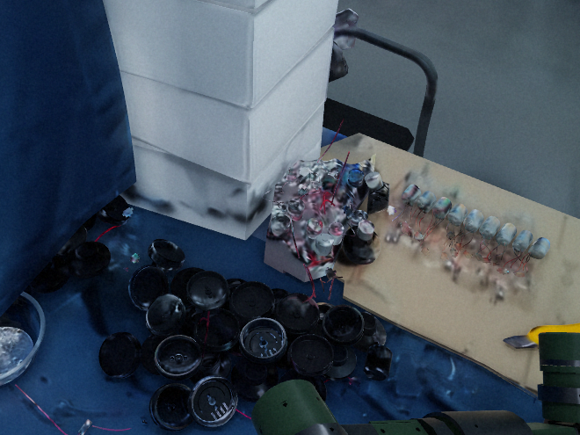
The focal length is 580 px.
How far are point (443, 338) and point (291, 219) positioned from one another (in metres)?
0.268

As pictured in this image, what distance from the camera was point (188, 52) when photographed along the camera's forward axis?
673 millimetres

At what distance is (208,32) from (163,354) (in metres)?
0.392

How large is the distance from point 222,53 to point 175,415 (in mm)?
429

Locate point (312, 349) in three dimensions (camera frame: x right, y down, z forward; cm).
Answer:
(2.9, 16.9, 74.8)

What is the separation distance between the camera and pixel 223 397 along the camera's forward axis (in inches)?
27.96

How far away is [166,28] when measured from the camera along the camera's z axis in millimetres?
658

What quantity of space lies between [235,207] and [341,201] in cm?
16.7

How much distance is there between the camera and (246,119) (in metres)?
0.720

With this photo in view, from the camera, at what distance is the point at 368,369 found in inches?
29.19

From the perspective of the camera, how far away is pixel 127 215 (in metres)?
0.886

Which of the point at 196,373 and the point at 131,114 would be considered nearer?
the point at 196,373

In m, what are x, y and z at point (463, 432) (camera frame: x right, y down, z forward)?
(0.135, 0.168, 0.456)

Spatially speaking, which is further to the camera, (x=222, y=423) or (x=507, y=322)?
(x=507, y=322)

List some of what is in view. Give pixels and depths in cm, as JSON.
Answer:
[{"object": "piled housing", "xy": [173, 365], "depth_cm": 71.9}, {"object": "black cylinder", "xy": [376, 364], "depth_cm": 73.8}, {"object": "white box", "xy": [228, 39], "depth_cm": 64.1}]

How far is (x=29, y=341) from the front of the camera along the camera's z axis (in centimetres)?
75.3

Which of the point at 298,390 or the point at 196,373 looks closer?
the point at 298,390

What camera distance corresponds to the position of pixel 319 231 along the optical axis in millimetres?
829
